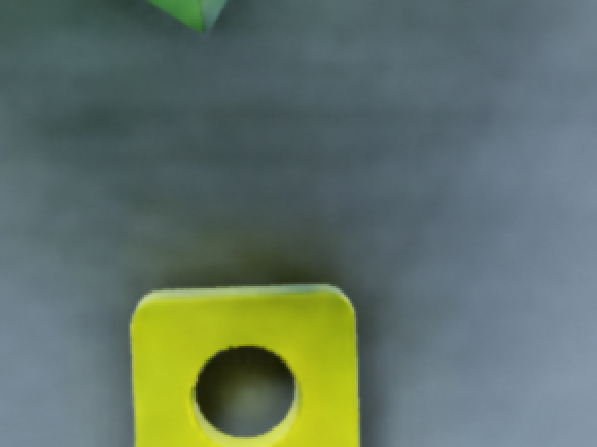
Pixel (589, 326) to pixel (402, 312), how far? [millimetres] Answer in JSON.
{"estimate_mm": 23}
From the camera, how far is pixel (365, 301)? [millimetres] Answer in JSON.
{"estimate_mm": 156}
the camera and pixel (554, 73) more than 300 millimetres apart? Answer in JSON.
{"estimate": false}
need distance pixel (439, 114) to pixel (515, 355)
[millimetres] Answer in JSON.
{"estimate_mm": 31}
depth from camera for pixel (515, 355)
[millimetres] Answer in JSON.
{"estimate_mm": 158}
